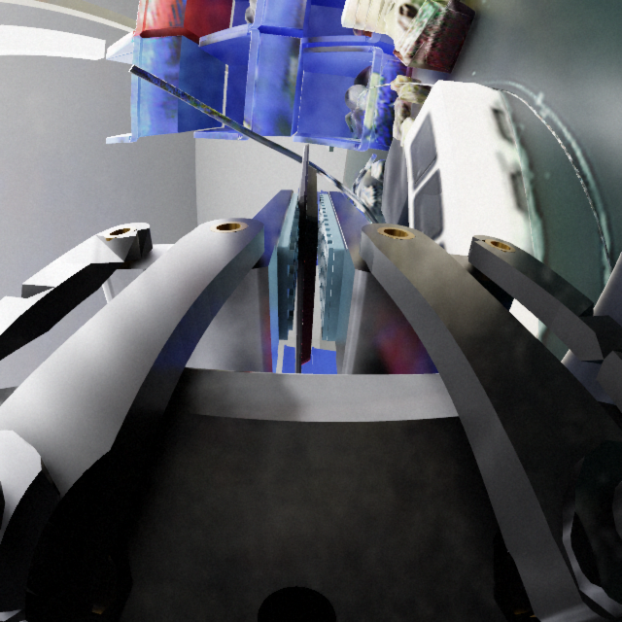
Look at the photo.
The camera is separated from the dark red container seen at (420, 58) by 0.19 metres.
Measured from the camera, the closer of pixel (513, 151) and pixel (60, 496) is pixel (60, 496).
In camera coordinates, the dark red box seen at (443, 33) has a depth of 0.16 metres.
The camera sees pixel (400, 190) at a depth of 0.30 metres.
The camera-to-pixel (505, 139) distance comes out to 0.13 metres.
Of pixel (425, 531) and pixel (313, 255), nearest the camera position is pixel (425, 531).
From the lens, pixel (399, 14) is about 0.17 metres away.
